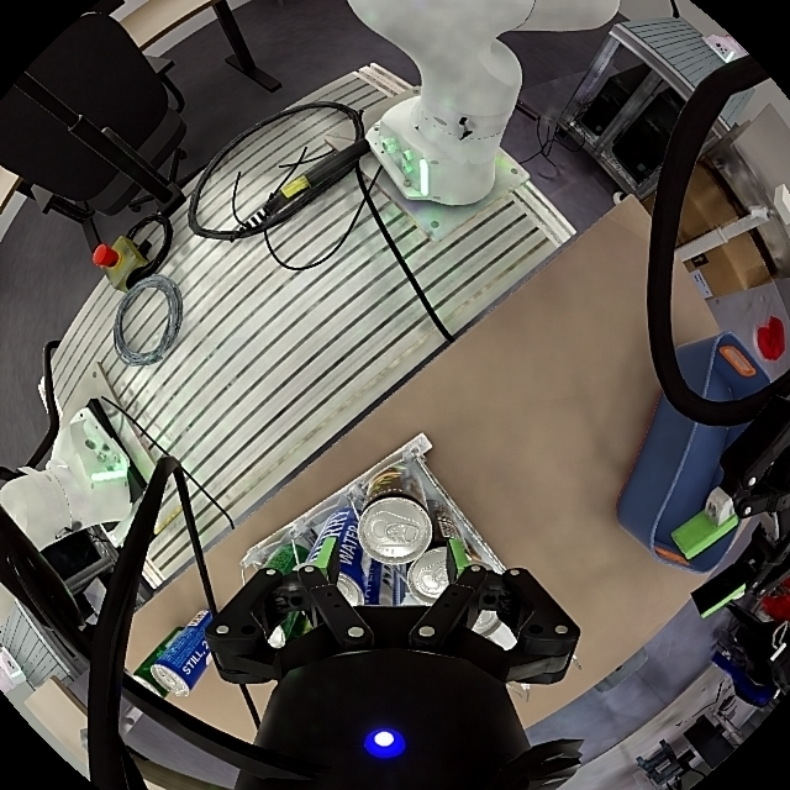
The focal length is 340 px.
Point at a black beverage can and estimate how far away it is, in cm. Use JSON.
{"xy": [384, 531], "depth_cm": 22.1}
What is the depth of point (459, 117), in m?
0.276
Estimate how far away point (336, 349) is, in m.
0.482
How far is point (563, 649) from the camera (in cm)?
8.7
